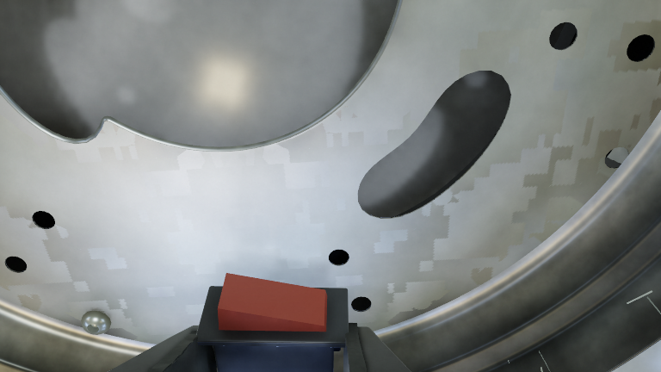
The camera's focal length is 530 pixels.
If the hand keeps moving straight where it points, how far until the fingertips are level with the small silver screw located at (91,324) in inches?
1.1 inches forward.
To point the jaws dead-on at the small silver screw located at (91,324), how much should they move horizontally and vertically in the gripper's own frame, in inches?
You'd move 2.1 inches left and 0.6 inches down.
